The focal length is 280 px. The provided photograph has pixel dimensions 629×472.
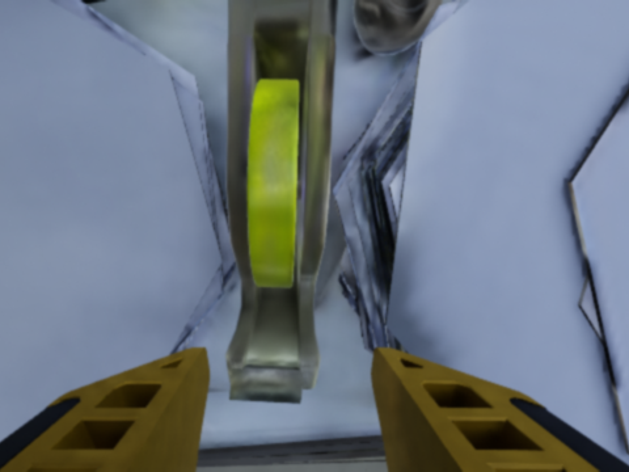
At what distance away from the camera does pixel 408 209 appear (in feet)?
0.516

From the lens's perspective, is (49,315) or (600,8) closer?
(600,8)

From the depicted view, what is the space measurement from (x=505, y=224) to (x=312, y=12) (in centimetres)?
15.6

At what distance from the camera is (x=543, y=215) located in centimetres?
16.4

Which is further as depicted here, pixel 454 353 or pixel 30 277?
pixel 30 277

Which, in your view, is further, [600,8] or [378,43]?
[378,43]

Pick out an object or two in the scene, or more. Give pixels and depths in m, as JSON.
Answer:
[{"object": "yellow tape roll", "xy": [271, 199], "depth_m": 0.120}]

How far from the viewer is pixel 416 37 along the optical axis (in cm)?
24.3

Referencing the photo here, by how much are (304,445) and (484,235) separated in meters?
0.273

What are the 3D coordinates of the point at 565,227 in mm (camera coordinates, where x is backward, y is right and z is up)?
(-166, 128, 4)

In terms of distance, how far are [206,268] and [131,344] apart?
8.9 cm

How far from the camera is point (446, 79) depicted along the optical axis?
15.4 centimetres

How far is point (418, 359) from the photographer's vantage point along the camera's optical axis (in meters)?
0.082

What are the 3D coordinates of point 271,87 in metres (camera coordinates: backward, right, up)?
(-0.134, -0.022, 0.072)

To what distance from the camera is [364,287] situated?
0.220 meters

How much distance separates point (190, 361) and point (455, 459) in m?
0.062

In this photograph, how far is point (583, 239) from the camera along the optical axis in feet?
0.534

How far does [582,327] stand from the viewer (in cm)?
17.1
